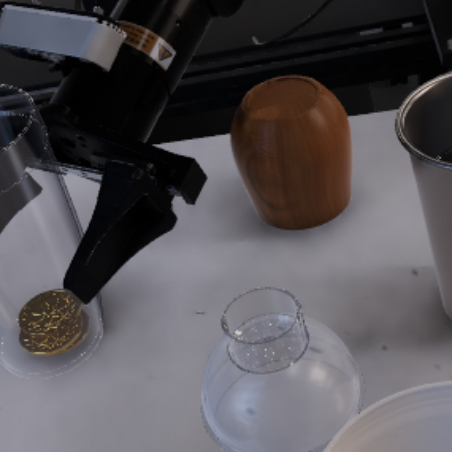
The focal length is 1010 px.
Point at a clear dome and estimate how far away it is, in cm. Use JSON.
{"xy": [271, 394], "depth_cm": 48.4}
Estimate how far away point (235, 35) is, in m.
0.895
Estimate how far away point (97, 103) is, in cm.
58.1
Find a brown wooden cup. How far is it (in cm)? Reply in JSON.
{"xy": [287, 124], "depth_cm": 60.1}
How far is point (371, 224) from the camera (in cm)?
63.9
